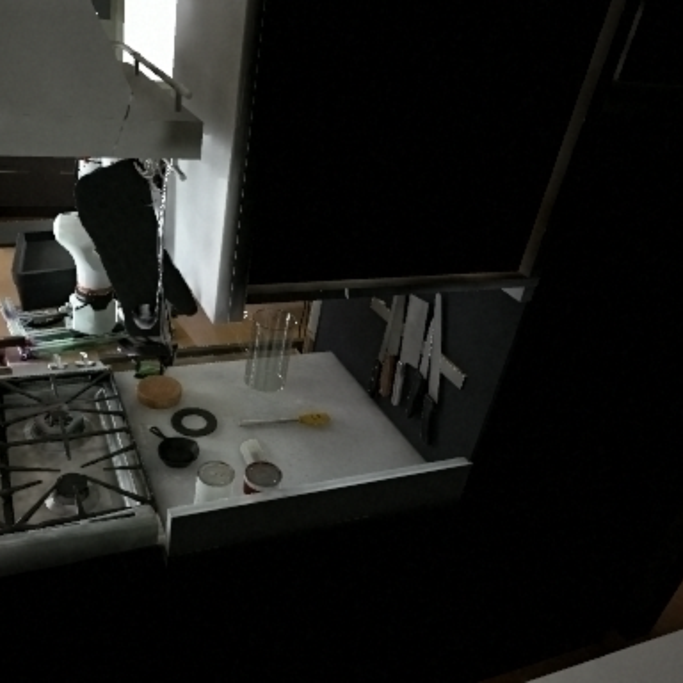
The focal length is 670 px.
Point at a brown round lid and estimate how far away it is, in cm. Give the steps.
Position in the image: (171, 390)
Edge pixels: (137, 392), (180, 392)
Apparent span = 180 - 137 = 43 px
Physical span ≈ 10.9 cm
Distance from the camera = focal length × physical span / apparent span = 670 × 10.9 / 43 = 169.8 cm
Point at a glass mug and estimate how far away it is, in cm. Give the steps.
Position in the image: (269, 354)
Edge pixels: (254, 389), (269, 307)
Apparent span = √((269 - 254)² + (389 - 307)²) = 83 px
Physical span ≈ 22.3 cm
Distance from the camera = focal length × physical span / apparent span = 670 × 22.3 / 83 = 180.0 cm
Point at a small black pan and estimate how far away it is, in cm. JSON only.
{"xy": [187, 454], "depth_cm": 152.8}
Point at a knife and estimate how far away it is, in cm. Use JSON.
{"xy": [379, 360], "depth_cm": 175.0}
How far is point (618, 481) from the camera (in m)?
1.790
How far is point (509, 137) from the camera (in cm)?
109.5
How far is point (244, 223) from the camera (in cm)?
96.9
